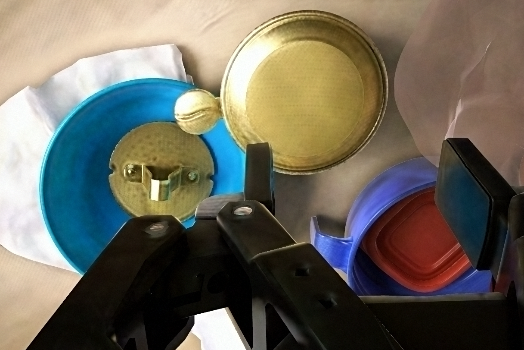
### Aligning with the spot at pixel x=381, y=224. Lateral correction? Vertical correction?
[1] left: 4.8cm, then down: 9.8cm
[2] right: 4.8cm, then down: 9.8cm
[3] left: 4.8cm, then up: 9.8cm
[4] right: 4.8cm, then up: 9.8cm
2

### Fingertips: closer than 20cm to the spot at pixel x=146, y=49?
[1] No
[2] Yes
2

### Robot self-check: advance 6cm in gripper direction; still short of the spot at pixel x=381, y=224?
[1] No
[2] Yes
2

### how far is the spot at pixel x=41, y=102 in front of gripper along the direction its pointing
[1] 13.4cm
[2] 29.4cm
1

